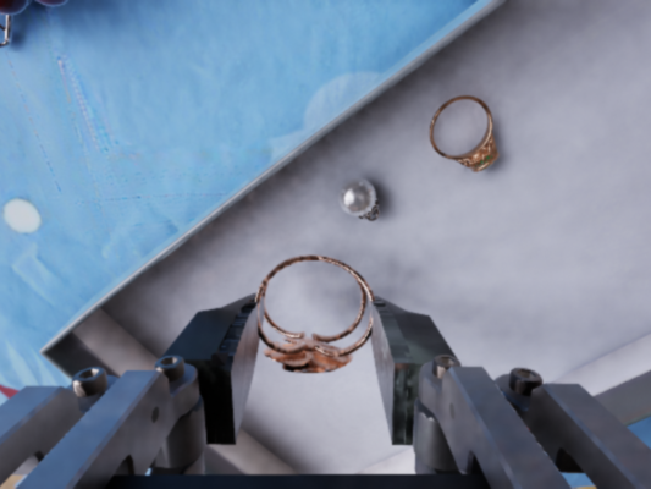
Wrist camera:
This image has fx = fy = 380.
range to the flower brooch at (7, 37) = 5in
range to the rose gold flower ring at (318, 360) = 5in
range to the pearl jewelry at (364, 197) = 5in
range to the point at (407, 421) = 3in
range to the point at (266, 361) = 7in
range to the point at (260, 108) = 5in
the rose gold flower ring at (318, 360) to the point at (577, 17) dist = 5in
